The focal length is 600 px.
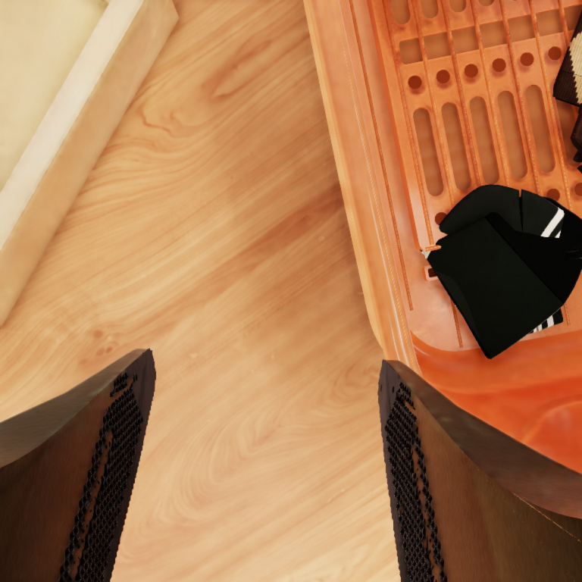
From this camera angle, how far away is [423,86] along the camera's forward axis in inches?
13.64

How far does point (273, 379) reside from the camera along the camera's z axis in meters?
0.364

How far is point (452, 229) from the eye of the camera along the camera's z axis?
34.6 cm

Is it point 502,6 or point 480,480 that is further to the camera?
point 502,6

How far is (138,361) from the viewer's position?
13.4 cm

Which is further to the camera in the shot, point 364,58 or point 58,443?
point 364,58

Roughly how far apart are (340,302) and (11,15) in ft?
0.842

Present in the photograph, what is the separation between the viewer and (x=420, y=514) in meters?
0.112

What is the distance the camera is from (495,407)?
306mm

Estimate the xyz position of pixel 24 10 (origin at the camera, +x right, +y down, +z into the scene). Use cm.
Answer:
(-15.6, -16.4, 35.3)

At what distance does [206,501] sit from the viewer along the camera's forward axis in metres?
0.365

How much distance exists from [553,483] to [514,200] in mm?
275

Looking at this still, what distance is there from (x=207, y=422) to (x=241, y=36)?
0.233 meters

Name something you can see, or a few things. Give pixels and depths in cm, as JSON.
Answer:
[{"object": "black sock", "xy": [492, 228], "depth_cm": 33.5}]

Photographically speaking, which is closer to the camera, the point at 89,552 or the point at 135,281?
the point at 89,552

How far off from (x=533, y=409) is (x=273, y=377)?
147 millimetres

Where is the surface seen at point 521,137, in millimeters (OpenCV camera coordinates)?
(133, -88, 347)

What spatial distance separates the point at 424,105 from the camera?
34.7cm
